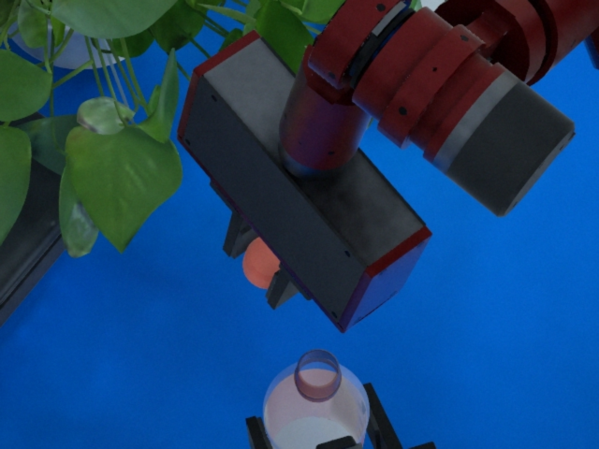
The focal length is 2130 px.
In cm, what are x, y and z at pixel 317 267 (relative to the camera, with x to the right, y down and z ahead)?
(1.0, 2.3, 115.1)

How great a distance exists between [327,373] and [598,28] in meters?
0.303

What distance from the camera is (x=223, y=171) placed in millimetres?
1181

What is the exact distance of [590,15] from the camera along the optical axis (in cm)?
109.2

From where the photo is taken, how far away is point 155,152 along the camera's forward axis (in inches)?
55.96

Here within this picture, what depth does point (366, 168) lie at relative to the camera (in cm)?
112.8

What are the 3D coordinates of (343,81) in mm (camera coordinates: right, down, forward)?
(21, -68, 1011)

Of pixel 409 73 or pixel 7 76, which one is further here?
pixel 7 76

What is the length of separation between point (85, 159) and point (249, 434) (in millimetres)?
227

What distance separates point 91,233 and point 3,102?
5.49 inches

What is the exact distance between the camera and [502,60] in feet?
3.419

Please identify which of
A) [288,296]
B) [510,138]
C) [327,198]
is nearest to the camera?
[510,138]

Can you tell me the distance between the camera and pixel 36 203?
1484 millimetres

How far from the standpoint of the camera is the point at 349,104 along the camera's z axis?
1.035 metres

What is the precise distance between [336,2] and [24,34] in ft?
0.668

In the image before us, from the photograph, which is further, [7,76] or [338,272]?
[7,76]

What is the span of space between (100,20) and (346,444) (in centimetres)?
31.6

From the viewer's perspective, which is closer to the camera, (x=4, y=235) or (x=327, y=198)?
(x=327, y=198)

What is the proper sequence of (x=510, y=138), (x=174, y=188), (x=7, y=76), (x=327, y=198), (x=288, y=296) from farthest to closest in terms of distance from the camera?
1. (x=174, y=188)
2. (x=7, y=76)
3. (x=288, y=296)
4. (x=327, y=198)
5. (x=510, y=138)

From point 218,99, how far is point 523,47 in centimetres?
18.2

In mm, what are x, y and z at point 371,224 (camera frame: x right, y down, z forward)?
(38, 0, 1115)

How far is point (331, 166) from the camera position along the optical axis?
1097 millimetres

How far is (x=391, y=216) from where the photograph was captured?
111.9 centimetres
